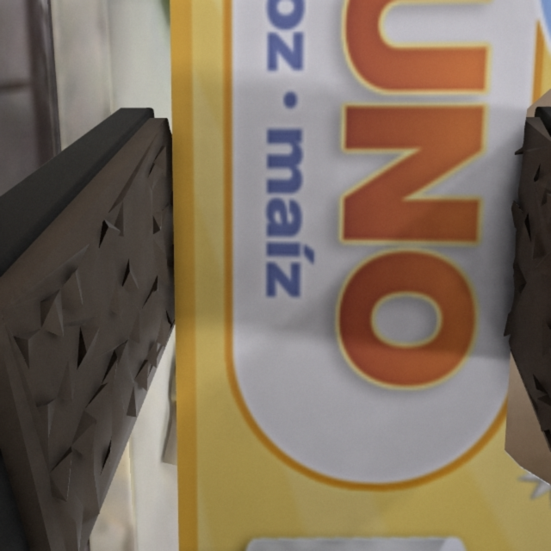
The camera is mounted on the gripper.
> Depth estimate for point (199, 144), please. (Unit: m)
0.075
> Which object lies further away from the lens, point (164, 459) or point (432, 133)?
point (164, 459)
> What's the depth to point (468, 227) (m)?
0.074
> From this vantage point, how far off is point (238, 248) (m)?
0.076
> If I'm looking through this camera, how far away is point (205, 18) (m)?
0.073
> From where this photo was taken, how far away is point (386, 198) (m)?
0.074
